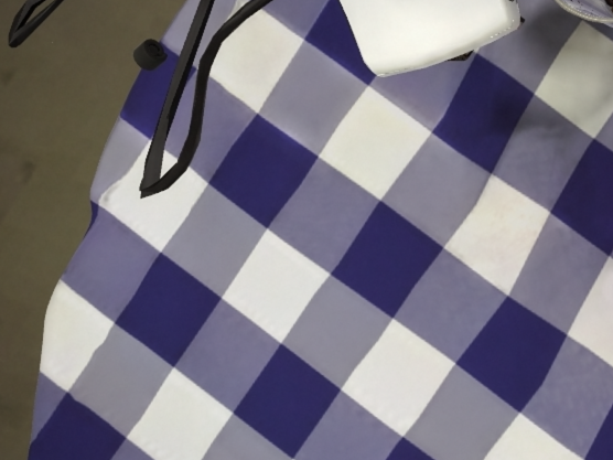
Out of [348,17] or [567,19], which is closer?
[348,17]

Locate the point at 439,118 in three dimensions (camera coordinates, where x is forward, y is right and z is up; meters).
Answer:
(1.794, 0.066, 0.055)

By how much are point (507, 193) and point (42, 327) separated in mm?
953

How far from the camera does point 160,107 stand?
185.2 cm

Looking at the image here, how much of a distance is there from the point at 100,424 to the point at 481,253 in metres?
0.219

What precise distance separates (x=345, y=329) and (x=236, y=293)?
2.46 inches

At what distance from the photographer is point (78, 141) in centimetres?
268.8

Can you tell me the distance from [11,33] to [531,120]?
0.325m

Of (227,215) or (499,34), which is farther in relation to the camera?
(227,215)

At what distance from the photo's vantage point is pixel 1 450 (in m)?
2.675

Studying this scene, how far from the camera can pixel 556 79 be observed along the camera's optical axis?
1774mm

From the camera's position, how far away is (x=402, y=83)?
1.804 metres

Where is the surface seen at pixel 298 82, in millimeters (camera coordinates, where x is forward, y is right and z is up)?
(1826, -4, 75)

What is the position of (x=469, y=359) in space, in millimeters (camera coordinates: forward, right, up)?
(1770, 80, -63)

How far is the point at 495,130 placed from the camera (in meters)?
1.782

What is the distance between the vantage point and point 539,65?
1779 millimetres

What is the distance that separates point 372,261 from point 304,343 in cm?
5.3

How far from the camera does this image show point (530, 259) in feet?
5.793

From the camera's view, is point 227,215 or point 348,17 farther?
point 227,215

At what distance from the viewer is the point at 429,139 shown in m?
1.795

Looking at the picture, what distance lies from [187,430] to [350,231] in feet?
0.428
